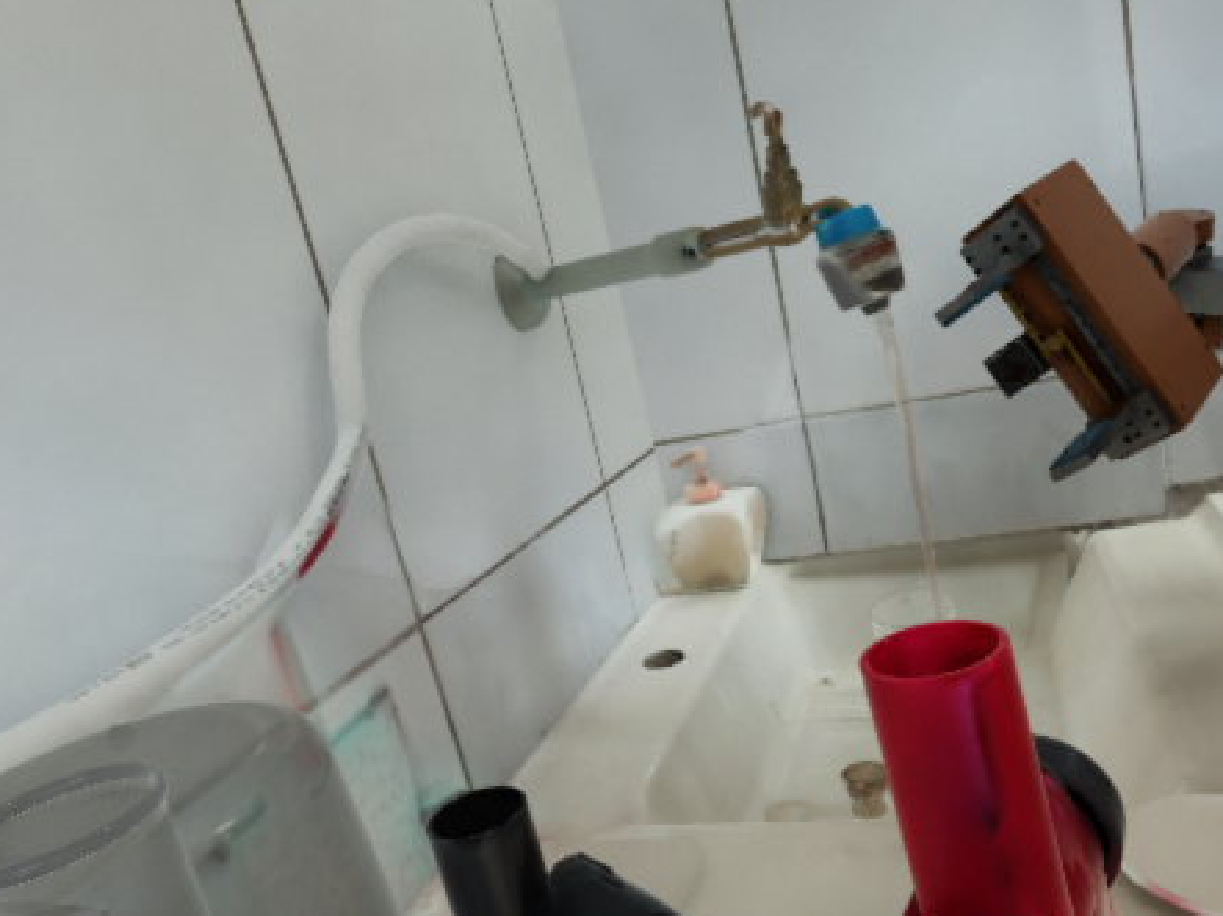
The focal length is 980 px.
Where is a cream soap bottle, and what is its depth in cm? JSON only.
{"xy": [726, 538], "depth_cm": 87.0}
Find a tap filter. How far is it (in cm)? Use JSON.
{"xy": [856, 278], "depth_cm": 52.9}
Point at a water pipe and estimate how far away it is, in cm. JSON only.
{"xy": [576, 275], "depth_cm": 65.1}
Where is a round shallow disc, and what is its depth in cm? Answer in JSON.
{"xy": [1174, 862], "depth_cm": 41.5}
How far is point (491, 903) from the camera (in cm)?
31.7
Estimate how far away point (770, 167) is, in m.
0.553
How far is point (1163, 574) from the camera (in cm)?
75.0
